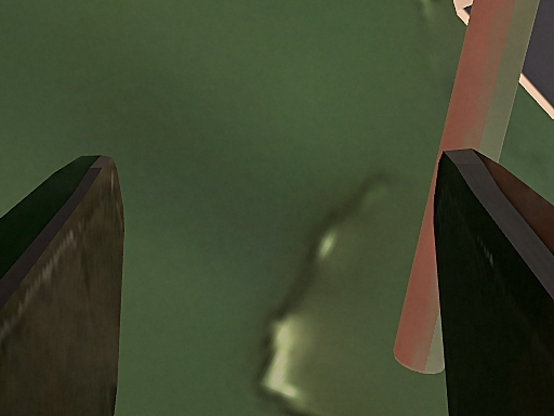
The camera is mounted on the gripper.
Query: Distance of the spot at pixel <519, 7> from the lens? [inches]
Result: Around 5.0 inches.
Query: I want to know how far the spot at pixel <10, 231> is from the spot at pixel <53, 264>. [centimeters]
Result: Around 0.6 centimeters.
